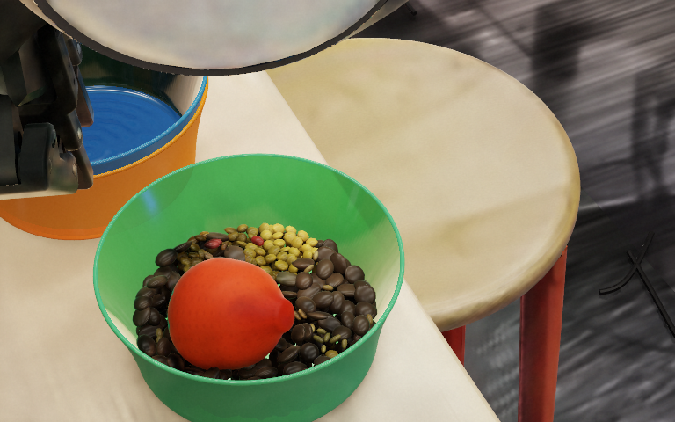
What's the distance to point [166, 250] from the camera position? Give it in meters. Roughly is fine.
0.54 metres.
What's the z-distance of point [610, 104] from the camera? Give it in meters. Roughly is fine.
2.14 metres.
Report the depth value at point [222, 18]. Give it in meters. Roughly is fine.
0.22 metres.
Quick one: depth of point [250, 366]? Give it in meters. Roughly is fine.
0.50 metres.
Measure how much further back point [479, 28] is relative to point [613, 272]. Give it in meters. Roughly is fine.
0.41 metres.
How far back from the lens is point [311, 247]? Give it in meters. Roughly is fine.
0.54 metres.
Kindly provide the distance between point [311, 247] and point [610, 104]. Give it in meters. Roughly is fine.
1.67 metres.
